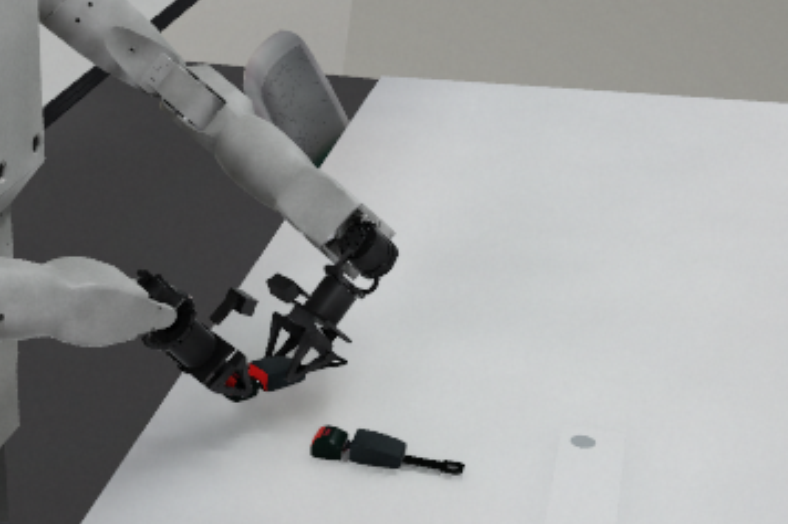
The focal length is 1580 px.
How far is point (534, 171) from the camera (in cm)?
322.5
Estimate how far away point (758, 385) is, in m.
2.402
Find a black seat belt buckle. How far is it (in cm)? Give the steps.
Position in the image: (364, 445)
Edges: (352, 444), (464, 466)
Apparent size = √((464 - 352)² + (466 - 444)²) = 114 px
Actual size ≈ 15.8 cm
Depth = focal length × actual size / apparent size = 1580 × 15.8 / 114 = 219.0 cm
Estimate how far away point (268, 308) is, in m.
2.641
